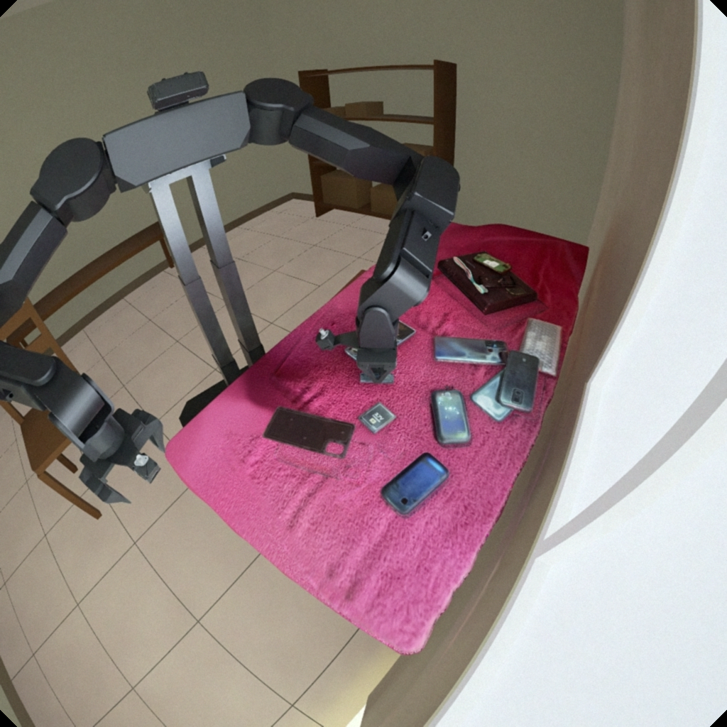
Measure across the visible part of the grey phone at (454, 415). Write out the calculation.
Real size ≈ 6.2 cm
Endpoints: (434, 419), (467, 413)
Apparent size = √((467 - 434)² + (419 - 413)²) = 34 px
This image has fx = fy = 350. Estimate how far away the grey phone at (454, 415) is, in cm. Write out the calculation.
Distance = focal length · real size / apparent size = 350 · 6.2 / 34 = 63.8 cm
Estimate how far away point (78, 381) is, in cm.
31.0
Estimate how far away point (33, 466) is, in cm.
85.9
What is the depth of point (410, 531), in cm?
47.6
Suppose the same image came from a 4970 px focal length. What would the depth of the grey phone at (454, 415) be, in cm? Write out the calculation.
Distance = focal length · real size / apparent size = 4970 · 6.2 / 34 = 906.3 cm
